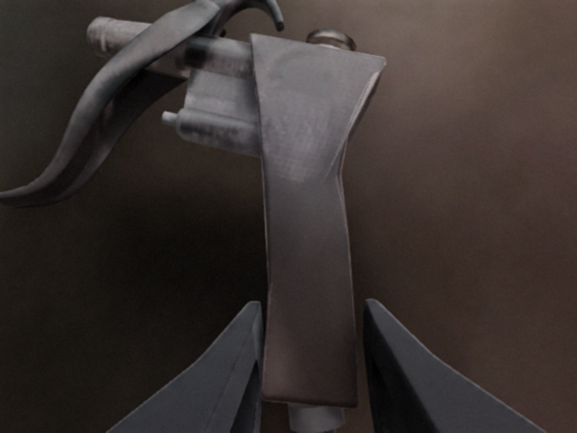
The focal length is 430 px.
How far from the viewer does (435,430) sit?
57 mm

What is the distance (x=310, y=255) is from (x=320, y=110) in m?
0.04

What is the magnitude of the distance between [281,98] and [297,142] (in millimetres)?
13

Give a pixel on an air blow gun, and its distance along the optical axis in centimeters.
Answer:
[260, 97], 11.9 centimeters

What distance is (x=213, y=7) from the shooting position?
0.419 ft

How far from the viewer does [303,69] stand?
12.0 centimetres

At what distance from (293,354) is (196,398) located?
4.1cm

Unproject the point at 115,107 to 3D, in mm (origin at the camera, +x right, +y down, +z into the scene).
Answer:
(-54, -34, 135)

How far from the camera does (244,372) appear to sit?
86 millimetres

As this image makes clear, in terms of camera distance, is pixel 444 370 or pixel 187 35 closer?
pixel 444 370

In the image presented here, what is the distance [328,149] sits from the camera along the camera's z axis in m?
0.12

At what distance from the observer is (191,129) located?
12.2 cm

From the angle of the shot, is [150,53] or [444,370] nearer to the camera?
[444,370]

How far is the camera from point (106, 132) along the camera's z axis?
0.13 meters

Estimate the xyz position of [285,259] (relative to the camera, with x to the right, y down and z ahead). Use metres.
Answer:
(-0.001, 0.011, 0.109)

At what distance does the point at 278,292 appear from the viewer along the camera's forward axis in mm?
107

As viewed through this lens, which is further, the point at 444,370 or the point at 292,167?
the point at 292,167
